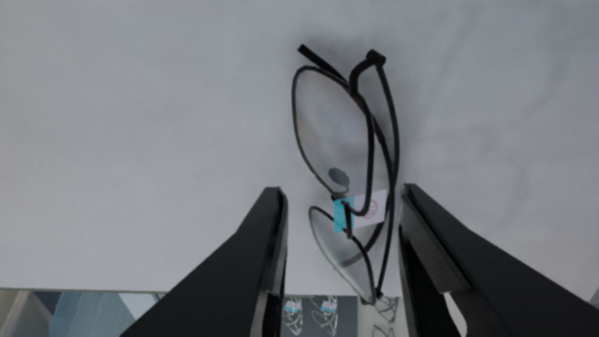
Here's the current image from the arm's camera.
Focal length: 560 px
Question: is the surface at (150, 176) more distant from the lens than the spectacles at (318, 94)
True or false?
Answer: true

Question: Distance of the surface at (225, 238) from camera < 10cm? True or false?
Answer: false

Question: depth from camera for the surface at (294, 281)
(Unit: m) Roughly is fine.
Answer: It's about 0.27m away.

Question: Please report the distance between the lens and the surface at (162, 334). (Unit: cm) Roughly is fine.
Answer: That's 9cm.

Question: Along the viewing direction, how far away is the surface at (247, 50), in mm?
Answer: It's about 167mm away.

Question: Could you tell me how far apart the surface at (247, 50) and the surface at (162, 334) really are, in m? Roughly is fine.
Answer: Around 0.10m.

